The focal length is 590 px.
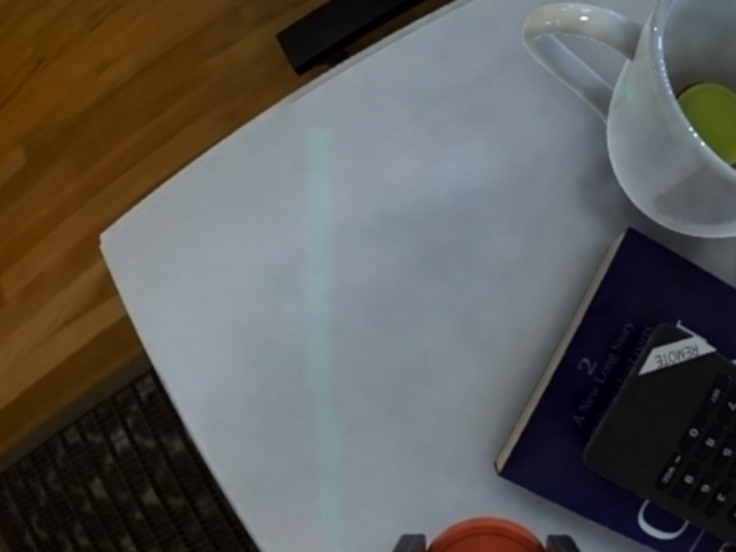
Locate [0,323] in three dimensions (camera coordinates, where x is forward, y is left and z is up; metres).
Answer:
(1.032, 0.751, -0.078)

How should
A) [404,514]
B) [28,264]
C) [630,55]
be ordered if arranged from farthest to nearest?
[28,264]
[404,514]
[630,55]

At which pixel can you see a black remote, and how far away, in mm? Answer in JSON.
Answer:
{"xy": [671, 437], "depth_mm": 167}

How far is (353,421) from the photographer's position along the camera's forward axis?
0.800 ft

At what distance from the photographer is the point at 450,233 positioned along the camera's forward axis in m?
0.24

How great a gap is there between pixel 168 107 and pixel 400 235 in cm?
87.4

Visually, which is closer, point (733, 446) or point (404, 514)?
point (733, 446)

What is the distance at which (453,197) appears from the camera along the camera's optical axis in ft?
0.80

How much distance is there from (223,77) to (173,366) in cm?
81.7

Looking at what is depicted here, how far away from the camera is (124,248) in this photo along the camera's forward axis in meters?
0.27

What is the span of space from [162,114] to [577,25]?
3.137ft

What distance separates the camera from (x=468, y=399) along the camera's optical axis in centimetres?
23.5

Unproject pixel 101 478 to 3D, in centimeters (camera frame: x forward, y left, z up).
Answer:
(96.1, 50.4, -35.3)

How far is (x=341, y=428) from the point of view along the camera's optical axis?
0.24 meters

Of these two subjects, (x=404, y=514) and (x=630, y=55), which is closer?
(x=630, y=55)

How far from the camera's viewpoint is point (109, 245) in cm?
27.6

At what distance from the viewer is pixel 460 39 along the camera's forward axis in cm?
24.9

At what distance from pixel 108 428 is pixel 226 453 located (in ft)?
2.73
